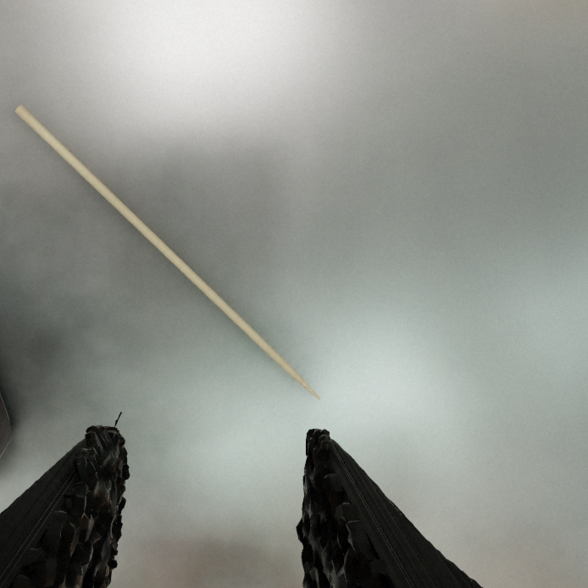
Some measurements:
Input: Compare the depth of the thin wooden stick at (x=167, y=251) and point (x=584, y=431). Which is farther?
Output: point (x=584, y=431)
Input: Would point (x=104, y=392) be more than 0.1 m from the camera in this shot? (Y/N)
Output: Y
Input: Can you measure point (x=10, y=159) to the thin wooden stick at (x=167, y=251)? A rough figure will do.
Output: 0.06 m
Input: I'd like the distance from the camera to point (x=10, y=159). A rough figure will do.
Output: 0.18 m
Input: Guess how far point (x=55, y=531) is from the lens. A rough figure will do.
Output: 0.06 m
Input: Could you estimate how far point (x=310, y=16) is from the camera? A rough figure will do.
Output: 0.19 m
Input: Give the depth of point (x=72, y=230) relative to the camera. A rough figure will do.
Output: 0.19 m
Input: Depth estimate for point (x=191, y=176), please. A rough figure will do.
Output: 0.20 m
